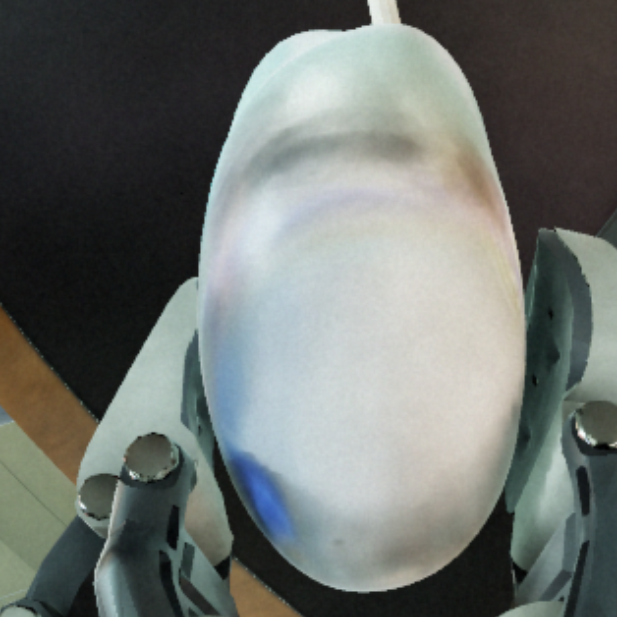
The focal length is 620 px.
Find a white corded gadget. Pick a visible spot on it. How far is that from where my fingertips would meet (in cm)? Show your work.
Where the fingertips would meet: at (361, 283), depth: about 12.9 cm
White corded gadget: at (358, 492), depth: about 7.9 cm
Forward = object depth - fingertip depth = 7.9 - 12.9 = -5.0 cm
Right of the fingertips: about 0.1 cm
Down from the fingertips: about 2.5 cm
Distance = sqrt(forward^2 + right^2 + down^2) = sqrt((-5.0)^2 + 0.1^2 + 2.5^2) = 5.6 cm
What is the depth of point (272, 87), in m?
0.088
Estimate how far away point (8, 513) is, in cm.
126.6
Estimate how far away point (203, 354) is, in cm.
8.5
